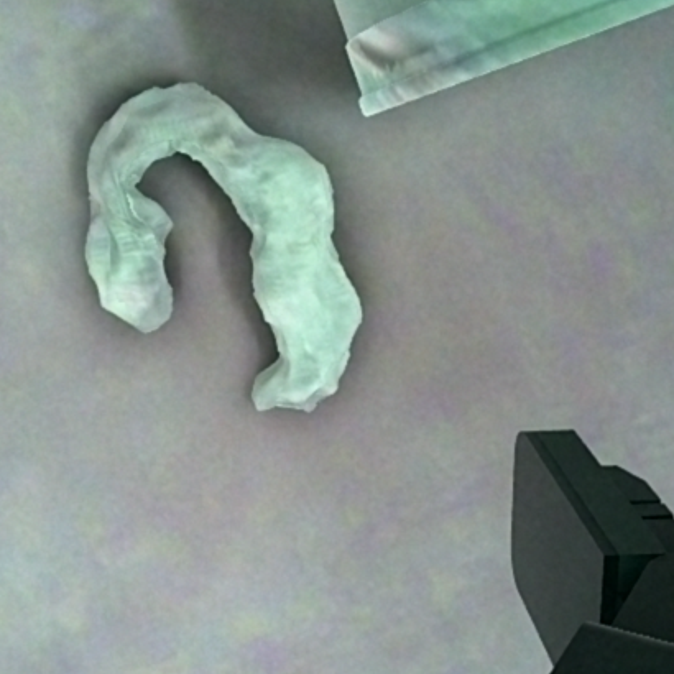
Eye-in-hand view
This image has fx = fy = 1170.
[request] How far from the camera would you say the crumpled white scrap at <300, 272> is?
1: 28 inches
2: 8 inches
3: 5 inches
4: 15 inches
[reply] 2
[request] Camera distance of the surface at <456, 74>? Roughly is fine.
[reply] 6 inches
[request] I want to know how far the surface at <224, 173> is from the camera.
1: 8 inches
2: 63 inches
3: 16 inches
4: 32 inches
[reply] 1
[request] How much is the distance from the surface at <618, 661> to the surface at <490, 0>?
1: 7 inches
2: 11 inches
3: 4 inches
[reply] 3
